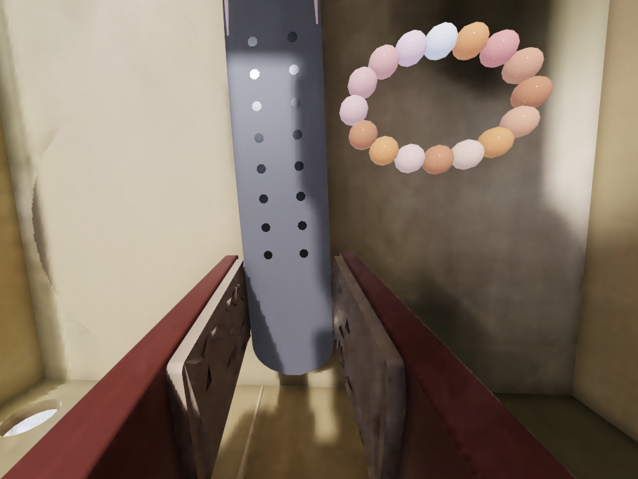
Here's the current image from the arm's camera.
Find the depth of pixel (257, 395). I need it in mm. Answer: Around 94 mm
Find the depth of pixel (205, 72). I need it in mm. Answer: Around 83 mm
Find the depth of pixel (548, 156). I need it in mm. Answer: Around 93 mm
